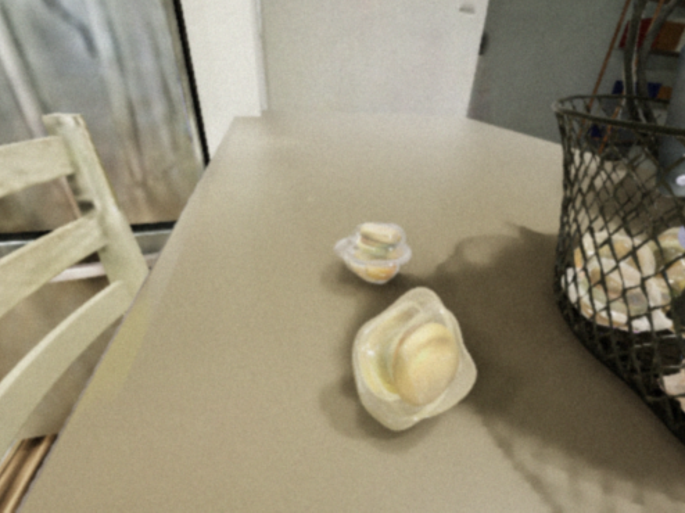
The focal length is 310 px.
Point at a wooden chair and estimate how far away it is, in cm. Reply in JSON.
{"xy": [126, 261], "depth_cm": 43.9}
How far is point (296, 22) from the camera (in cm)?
121.4
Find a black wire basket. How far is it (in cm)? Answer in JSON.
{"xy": [664, 415], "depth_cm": 11.9}
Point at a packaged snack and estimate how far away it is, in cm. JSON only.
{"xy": [416, 363], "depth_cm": 9.6}
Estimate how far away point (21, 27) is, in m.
0.496
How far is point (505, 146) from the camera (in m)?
0.589
